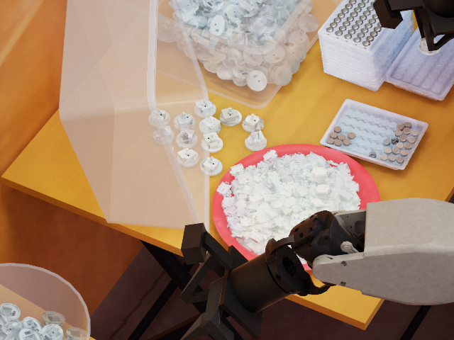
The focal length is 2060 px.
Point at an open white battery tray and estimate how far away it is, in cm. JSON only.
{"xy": [381, 127], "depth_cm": 303.0}
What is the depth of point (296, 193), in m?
2.92
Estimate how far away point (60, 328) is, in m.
2.77
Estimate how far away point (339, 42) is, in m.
3.08
